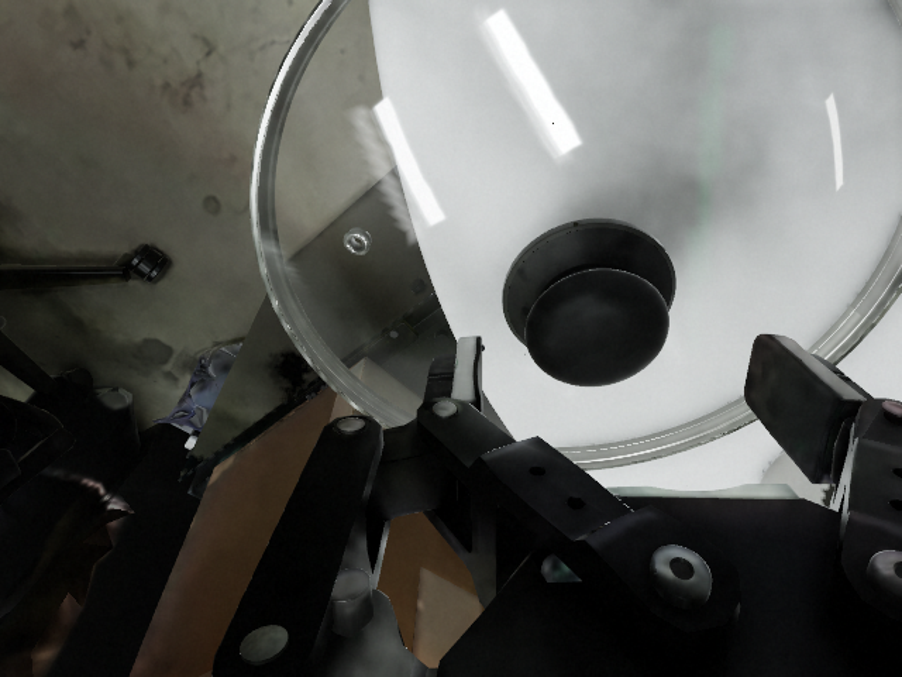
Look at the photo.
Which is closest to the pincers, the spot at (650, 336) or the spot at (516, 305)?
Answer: Go with the spot at (650, 336).
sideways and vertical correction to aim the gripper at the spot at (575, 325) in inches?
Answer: Jog 0.3 inches to the left and 0.2 inches up.
